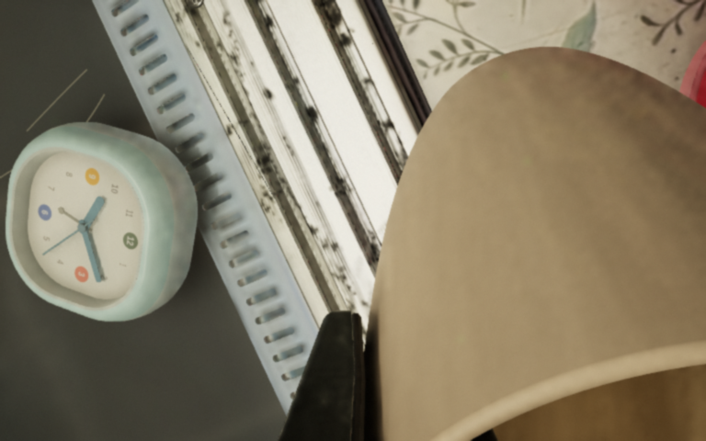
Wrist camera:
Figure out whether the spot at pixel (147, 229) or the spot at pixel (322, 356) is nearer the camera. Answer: The spot at pixel (322, 356).
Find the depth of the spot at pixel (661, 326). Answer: Approx. 0.060 metres.
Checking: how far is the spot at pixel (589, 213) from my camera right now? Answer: Approx. 0.077 metres.
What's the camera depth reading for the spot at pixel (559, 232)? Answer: Approx. 0.077 metres.
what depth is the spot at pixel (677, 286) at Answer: Approx. 0.064 metres.
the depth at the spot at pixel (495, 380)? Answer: Approx. 0.064 metres.
